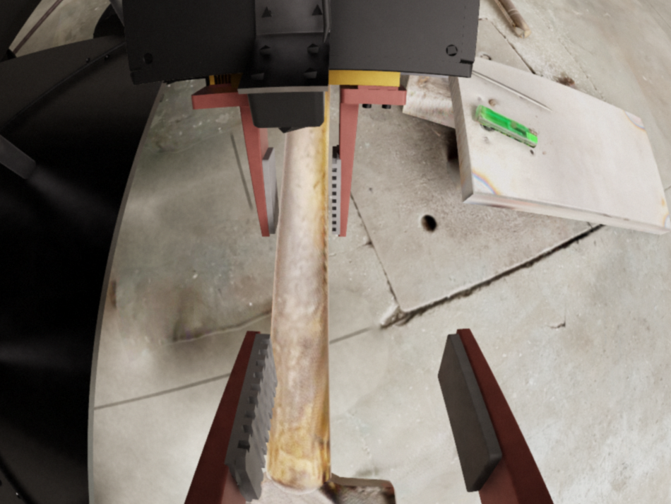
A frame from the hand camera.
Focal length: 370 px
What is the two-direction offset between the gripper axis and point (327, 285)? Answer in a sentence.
In gripper coordinates, pointing the fingers straight at point (327, 285) calls for a shift of 1.1 cm to the left and 1.9 cm down.
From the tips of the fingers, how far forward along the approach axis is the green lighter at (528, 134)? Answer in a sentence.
For the fingertips to be even with the green lighter, the arm must advance 31.1 cm.
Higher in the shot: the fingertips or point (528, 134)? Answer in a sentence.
In the shot, point (528, 134) appears higher than the fingertips.
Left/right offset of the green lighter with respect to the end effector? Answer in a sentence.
Measured left/right from the fingertips, the green lighter sits 21.5 cm to the right.
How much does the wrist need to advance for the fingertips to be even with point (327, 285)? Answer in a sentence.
Projected onto the approach axis, the distance from the fingertips to point (327, 285) comes to 6.6 cm.
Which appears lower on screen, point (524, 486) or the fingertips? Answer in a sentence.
Point (524, 486) is lower in the image.
